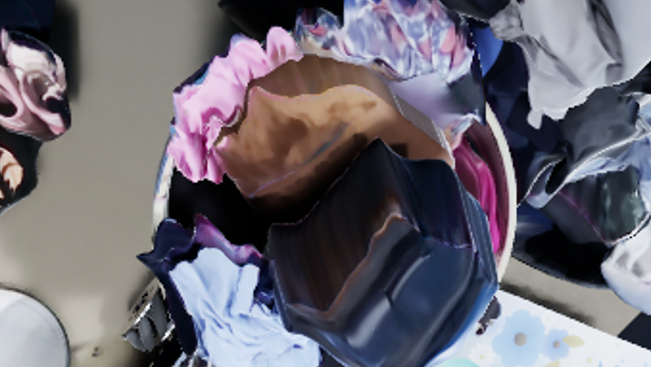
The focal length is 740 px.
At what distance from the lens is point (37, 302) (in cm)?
134.5

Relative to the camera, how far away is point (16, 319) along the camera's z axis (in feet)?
4.374

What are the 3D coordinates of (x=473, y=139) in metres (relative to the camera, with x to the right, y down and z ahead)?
(0.191, -0.056, 0.999)

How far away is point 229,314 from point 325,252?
0.478ft

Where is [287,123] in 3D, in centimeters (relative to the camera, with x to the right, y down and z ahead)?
(-4.5, -6.5, 82.7)

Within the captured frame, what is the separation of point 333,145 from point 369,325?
8.47 inches

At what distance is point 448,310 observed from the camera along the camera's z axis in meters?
0.735

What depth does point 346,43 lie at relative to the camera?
2.716 ft

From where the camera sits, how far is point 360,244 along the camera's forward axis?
2.486 ft

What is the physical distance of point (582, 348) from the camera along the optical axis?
3.479ft

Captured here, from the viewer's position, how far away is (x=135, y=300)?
4.650 feet

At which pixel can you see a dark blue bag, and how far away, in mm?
(396, 237), 747 mm

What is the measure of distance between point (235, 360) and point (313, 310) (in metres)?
0.148

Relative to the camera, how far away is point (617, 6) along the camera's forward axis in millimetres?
725
